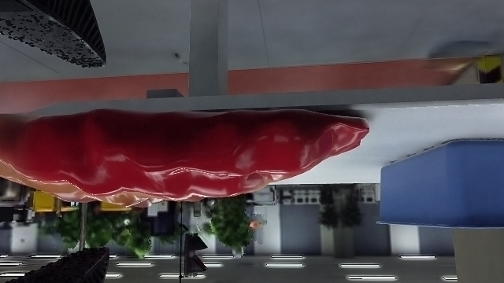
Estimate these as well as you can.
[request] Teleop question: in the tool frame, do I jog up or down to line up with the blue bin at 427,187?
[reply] down
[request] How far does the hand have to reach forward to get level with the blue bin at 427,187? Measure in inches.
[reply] 8.2
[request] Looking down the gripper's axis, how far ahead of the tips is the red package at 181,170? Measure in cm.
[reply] 1.9
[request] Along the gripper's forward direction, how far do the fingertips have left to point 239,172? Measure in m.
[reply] 0.033
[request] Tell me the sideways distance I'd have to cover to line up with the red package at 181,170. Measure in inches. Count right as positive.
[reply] 1.1
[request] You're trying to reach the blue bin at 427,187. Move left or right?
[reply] right
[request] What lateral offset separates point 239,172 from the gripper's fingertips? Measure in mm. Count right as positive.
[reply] 56
